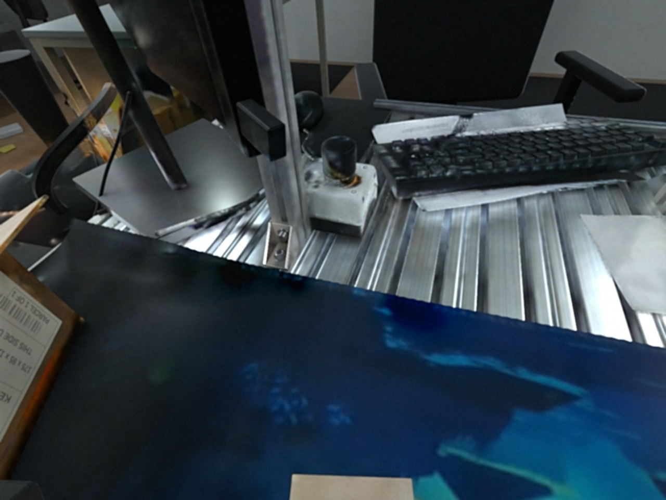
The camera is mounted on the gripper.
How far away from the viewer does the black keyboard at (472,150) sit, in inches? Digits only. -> 16.9
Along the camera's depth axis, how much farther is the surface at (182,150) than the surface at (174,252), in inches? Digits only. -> 5.9
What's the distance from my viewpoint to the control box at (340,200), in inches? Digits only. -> 13.3
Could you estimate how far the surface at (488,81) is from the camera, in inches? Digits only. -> 41.3
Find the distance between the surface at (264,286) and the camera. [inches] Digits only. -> 12.6
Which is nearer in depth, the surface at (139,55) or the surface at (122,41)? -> surface at (122,41)
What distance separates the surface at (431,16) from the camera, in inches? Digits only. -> 36.4
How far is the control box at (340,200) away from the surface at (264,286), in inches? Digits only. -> 4.5
